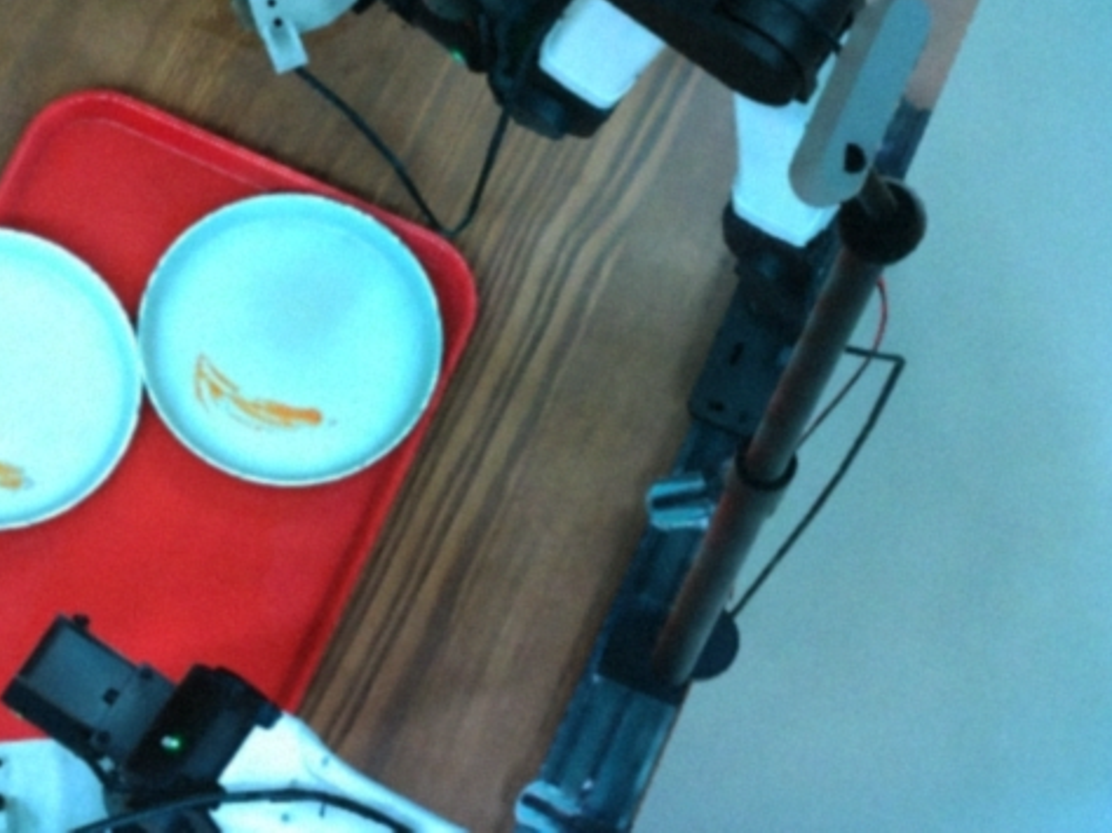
the white plate at x=254, y=385 est. width (cm)	18
